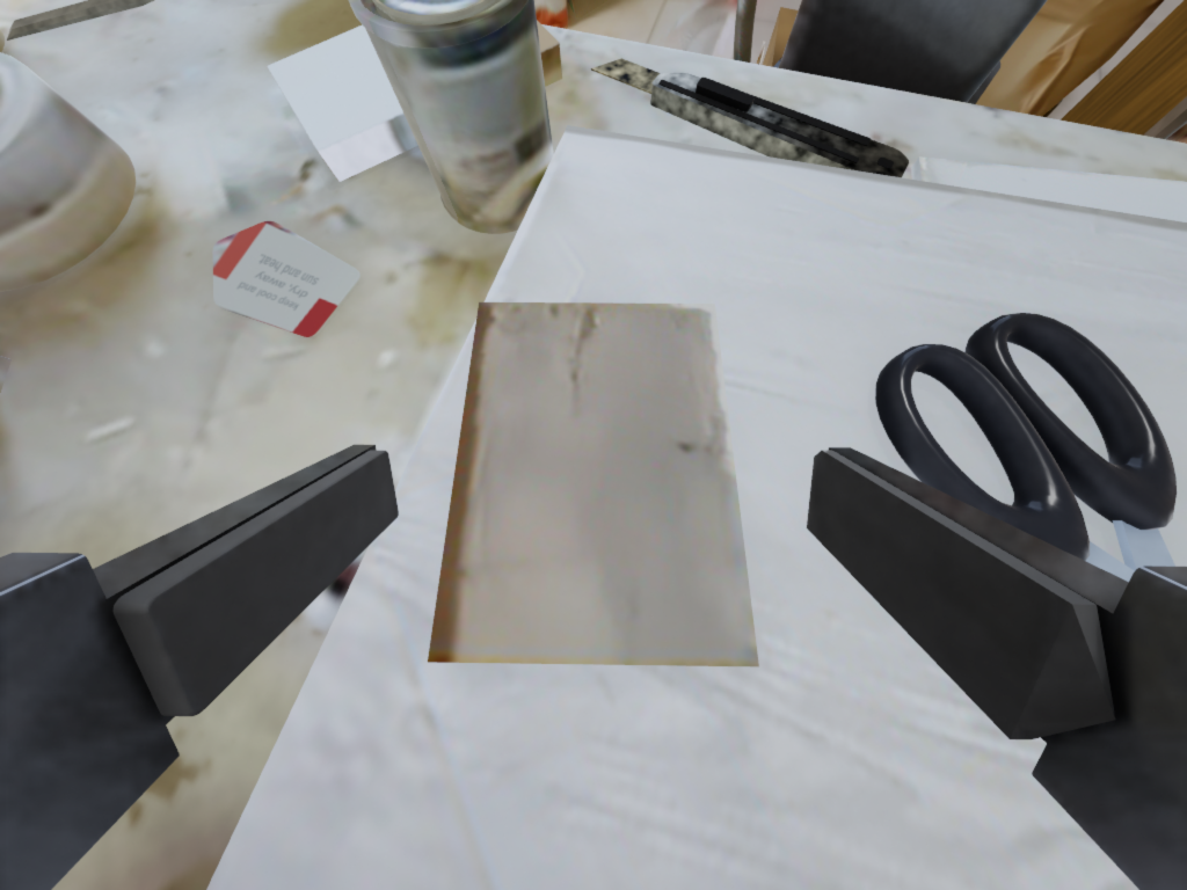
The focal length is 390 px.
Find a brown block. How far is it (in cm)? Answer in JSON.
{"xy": [558, 552], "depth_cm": 8.9}
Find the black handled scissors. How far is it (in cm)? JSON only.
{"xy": [1007, 406], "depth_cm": 11.9}
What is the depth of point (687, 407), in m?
0.10
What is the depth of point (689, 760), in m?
0.10
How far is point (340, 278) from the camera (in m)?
0.21
